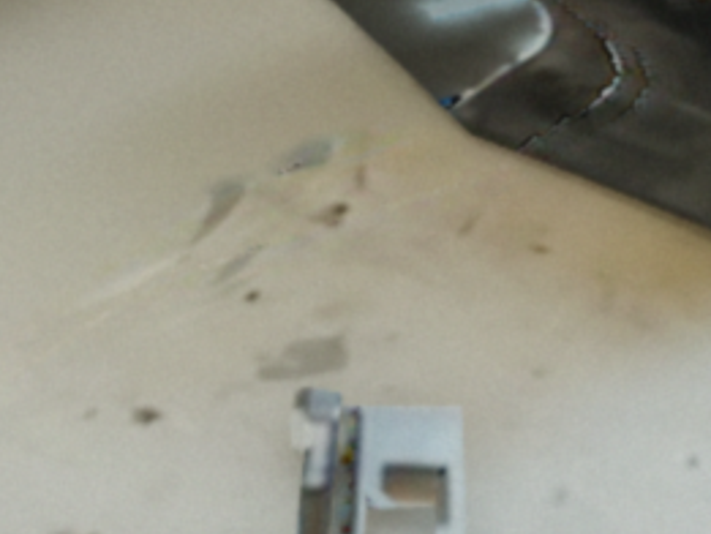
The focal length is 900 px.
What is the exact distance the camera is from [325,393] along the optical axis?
7.58 inches

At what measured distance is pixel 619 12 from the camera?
36.1 cm

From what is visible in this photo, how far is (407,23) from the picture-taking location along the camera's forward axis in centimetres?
35.6

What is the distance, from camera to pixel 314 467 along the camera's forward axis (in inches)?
6.98

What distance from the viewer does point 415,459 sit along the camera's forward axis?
7.34 inches

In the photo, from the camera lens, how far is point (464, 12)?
1.184 feet

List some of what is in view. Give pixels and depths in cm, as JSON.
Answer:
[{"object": "dark printer panel", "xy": [614, 4], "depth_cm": 36.6}]
